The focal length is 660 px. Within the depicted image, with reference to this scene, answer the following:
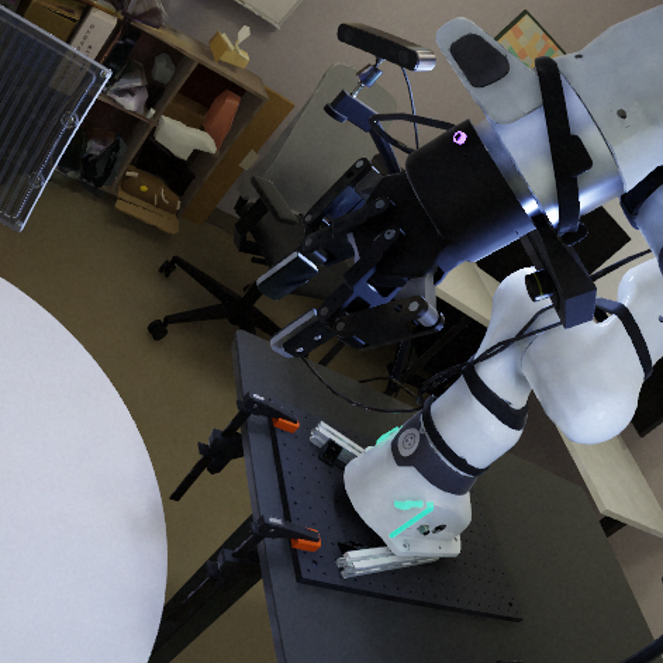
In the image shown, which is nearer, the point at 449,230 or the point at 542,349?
the point at 449,230

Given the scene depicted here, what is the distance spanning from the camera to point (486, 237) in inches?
13.76

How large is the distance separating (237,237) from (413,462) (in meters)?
1.644

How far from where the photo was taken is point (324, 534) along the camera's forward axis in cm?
82.3

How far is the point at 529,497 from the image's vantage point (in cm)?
134.7

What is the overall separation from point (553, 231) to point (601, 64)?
0.350 ft

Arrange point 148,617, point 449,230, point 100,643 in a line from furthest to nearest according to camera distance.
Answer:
point 148,617 → point 100,643 → point 449,230

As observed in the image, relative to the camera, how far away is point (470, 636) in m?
0.870

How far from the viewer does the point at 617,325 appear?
0.694 meters

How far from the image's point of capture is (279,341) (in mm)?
398

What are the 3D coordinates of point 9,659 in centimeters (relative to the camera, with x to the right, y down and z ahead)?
(-38.1, 34.4, 62.0)

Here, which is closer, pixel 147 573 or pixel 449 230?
pixel 449 230

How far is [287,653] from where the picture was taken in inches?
25.76

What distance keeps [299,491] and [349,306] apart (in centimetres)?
51.3

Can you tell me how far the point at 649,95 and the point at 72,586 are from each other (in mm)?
794

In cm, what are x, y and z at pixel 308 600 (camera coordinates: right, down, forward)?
(-3.2, 31.7, 73.5)

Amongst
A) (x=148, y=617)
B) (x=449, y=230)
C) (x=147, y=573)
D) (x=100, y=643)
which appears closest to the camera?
(x=449, y=230)

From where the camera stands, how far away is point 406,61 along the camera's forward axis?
82.9 cm

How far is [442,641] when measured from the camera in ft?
2.710

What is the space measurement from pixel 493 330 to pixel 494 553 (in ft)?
1.556

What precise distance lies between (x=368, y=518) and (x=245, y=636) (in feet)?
3.600

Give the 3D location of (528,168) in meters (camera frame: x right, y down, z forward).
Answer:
(0.096, -0.086, 0.319)

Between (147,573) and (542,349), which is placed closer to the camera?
(542,349)
